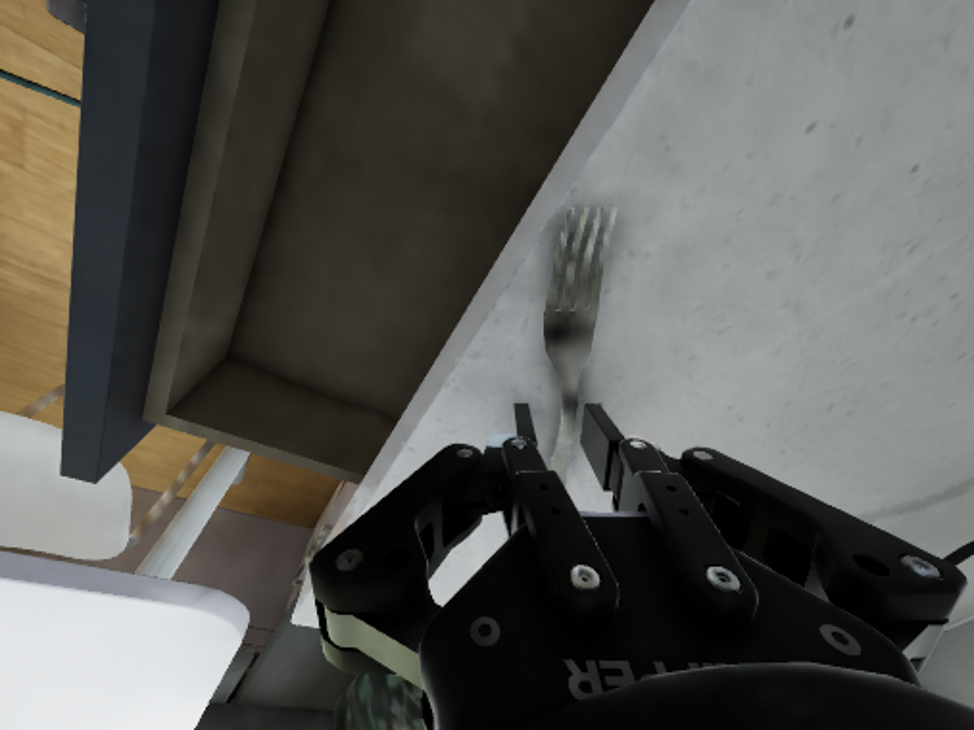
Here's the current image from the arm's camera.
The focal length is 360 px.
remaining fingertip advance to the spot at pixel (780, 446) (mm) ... 36
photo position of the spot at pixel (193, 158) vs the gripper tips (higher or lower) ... higher
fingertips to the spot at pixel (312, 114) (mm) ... 245
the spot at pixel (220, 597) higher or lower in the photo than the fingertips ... lower
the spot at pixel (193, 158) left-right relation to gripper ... left
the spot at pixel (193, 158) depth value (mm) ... 172
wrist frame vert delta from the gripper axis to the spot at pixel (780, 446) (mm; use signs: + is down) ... 32
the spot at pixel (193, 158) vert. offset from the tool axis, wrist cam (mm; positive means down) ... -118
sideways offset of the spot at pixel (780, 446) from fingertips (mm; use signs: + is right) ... 139
